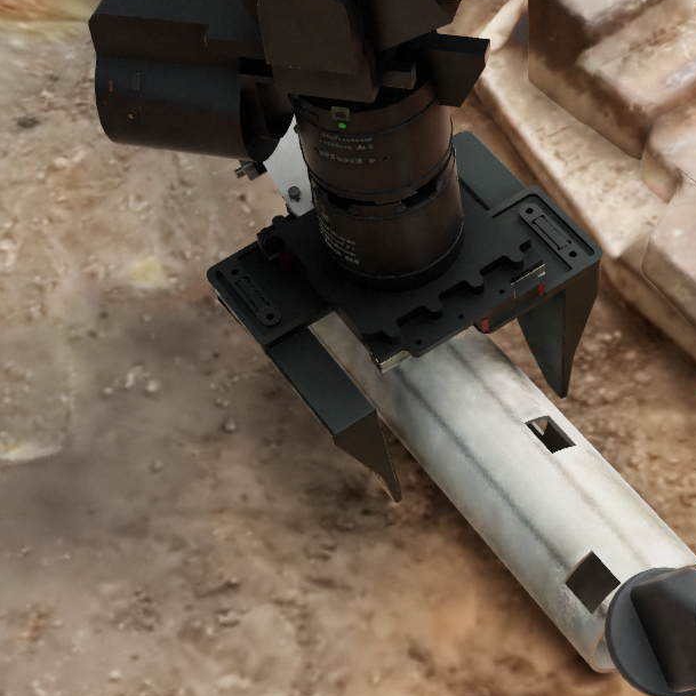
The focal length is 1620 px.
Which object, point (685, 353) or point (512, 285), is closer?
point (512, 285)

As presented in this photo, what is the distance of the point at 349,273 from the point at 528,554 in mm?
135

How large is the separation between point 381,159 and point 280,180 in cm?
11.1

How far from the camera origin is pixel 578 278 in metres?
0.663

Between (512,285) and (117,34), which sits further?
(512,285)

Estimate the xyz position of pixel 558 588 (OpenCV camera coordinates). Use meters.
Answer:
(0.084, 0.095, 0.644)

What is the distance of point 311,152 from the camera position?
596 mm

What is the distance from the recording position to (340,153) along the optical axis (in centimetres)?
58.3

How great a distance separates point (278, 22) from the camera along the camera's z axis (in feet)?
1.699

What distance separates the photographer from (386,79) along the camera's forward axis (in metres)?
0.547

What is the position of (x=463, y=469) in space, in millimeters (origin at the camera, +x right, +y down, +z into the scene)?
(48, 51, 680)

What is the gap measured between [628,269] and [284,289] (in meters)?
0.183

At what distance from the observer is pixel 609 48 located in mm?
793

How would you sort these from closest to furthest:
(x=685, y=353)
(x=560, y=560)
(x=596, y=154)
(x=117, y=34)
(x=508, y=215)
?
(x=117, y=34)
(x=560, y=560)
(x=508, y=215)
(x=685, y=353)
(x=596, y=154)

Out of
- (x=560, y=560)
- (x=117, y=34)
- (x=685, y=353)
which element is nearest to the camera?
(x=117, y=34)

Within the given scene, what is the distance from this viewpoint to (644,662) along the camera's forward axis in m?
0.425

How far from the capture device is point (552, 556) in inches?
25.43

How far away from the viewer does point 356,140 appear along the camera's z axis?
0.574 m

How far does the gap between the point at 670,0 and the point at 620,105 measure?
0.057 metres

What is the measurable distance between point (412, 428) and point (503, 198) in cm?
10.7

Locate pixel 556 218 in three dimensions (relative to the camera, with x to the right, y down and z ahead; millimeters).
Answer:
(87, -54, 681)

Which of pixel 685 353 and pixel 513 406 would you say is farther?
pixel 685 353

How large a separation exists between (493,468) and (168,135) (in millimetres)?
193
